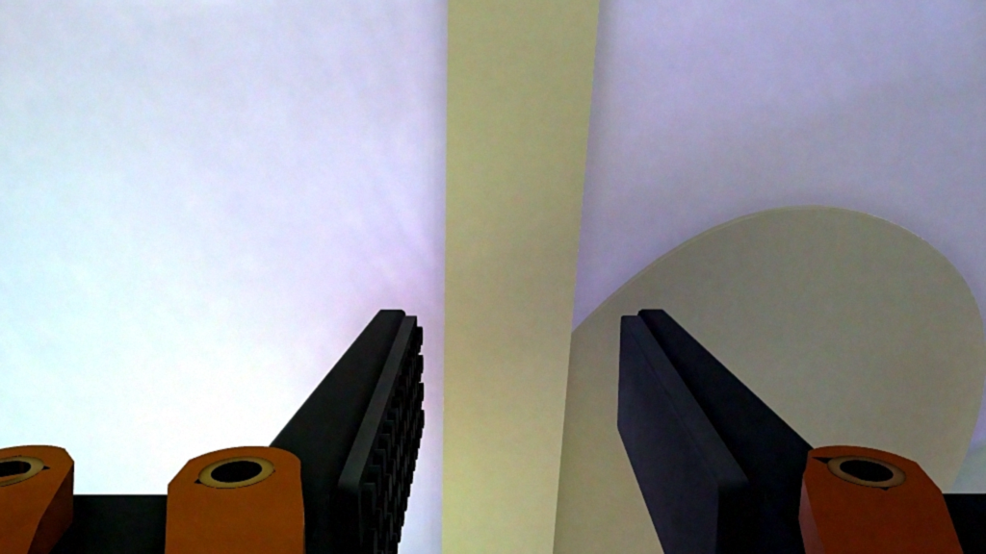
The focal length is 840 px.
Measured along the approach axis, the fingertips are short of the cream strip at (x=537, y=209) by 1.8 cm.
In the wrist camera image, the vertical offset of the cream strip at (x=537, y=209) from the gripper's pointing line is 2.5 cm up.
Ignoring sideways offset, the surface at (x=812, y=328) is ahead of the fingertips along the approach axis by 2.6 cm.
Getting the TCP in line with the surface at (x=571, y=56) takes 0.8 cm to the right and 5.2 cm up.
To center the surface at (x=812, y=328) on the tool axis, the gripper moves 5.8 cm to the right and 0.1 cm up.
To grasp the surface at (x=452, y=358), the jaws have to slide left.
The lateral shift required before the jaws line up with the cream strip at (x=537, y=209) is 0.3 cm to the right.
